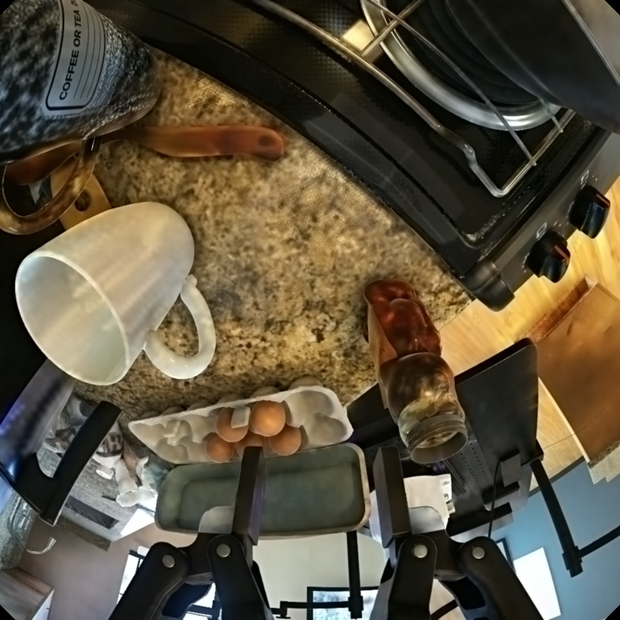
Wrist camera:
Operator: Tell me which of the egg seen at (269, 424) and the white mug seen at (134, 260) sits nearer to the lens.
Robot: It's the white mug.
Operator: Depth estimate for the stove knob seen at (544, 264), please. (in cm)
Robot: Depth: 21.2 cm.
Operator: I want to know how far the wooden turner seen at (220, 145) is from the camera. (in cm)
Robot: Estimated at 17.7 cm.
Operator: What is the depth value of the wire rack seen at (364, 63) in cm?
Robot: Somewhere near 13.1 cm.
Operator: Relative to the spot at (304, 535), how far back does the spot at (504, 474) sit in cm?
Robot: Estimated 32.4 cm.
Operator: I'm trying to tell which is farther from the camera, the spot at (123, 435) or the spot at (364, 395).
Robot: I think the spot at (364, 395).
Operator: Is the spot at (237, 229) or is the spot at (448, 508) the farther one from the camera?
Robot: The spot at (448, 508) is further away.
